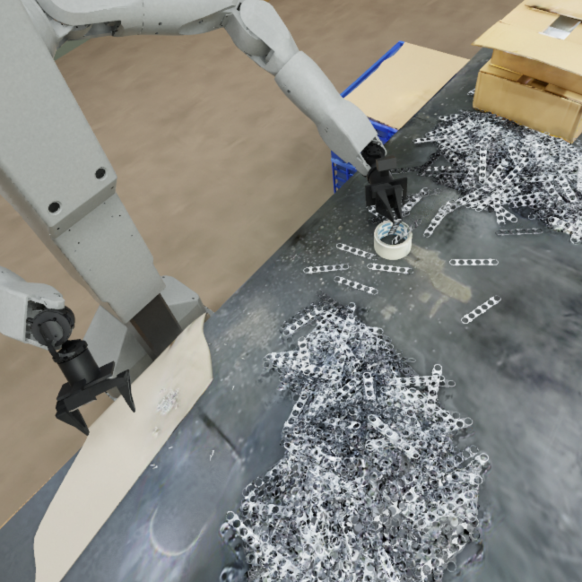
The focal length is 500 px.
The camera's distance to the spot at [211, 425] comes out to 107 centimeters.
Of the spot at [502, 334] and the spot at [49, 421], the shallower in depth is the spot at [502, 334].
The z-distance from the camera to the spot at [42, 0] is 92 centimeters.
The Euclidean distance from the spot at [49, 421] to the spot at [42, 0] measures 174 centimeters.
The image puts the spot at [212, 421] at a depth of 108 centimeters.
